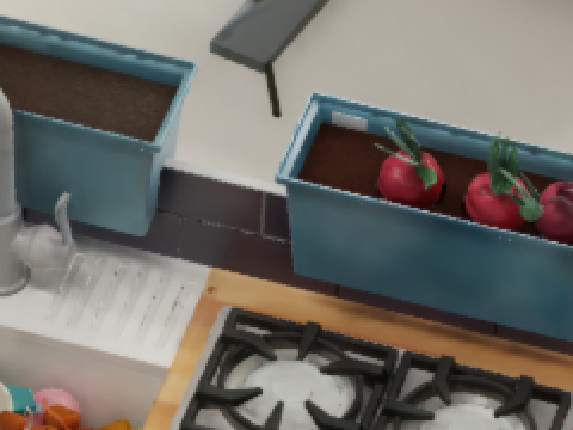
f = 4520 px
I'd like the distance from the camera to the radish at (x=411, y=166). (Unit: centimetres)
Estimated at 345 cm.

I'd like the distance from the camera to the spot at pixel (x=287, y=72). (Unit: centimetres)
Estimated at 463 cm.

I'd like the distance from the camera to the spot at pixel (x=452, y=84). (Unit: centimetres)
Estimated at 463 cm.

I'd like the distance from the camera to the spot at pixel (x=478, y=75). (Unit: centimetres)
Estimated at 464 cm.

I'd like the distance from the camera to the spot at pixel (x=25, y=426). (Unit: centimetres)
Estimated at 349 cm.

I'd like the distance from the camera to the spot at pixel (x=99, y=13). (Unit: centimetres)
Estimated at 468 cm.

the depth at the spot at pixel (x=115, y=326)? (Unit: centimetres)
I'd estimate 355 cm.

